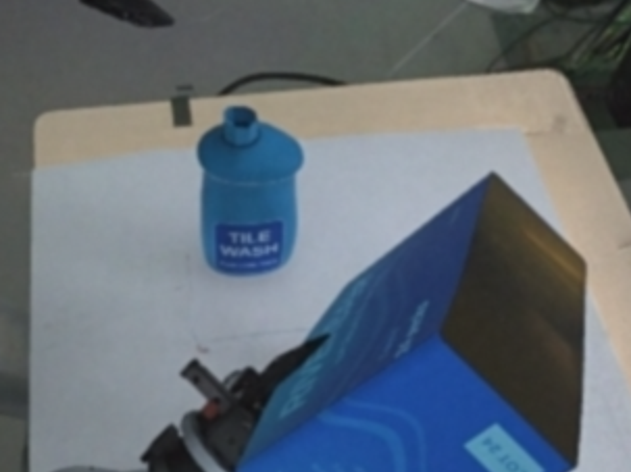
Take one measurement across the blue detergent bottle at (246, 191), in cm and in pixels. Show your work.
Physical size ≈ 7.8 cm
Edge pixels: (199, 191), (295, 191)
Apparent size = 295 − 199 = 96 px
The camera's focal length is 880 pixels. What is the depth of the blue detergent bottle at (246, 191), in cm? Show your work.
Depth = focal length × physical size ÷ apparent size = 880 × 7.8 ÷ 96 = 71.5 cm
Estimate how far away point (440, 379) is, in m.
0.452
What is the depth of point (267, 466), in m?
0.507
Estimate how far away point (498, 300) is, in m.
0.518
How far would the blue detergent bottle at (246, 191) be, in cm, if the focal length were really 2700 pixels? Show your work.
Depth = focal length × physical size ÷ apparent size = 2700 × 7.8 ÷ 96 = 219.4 cm
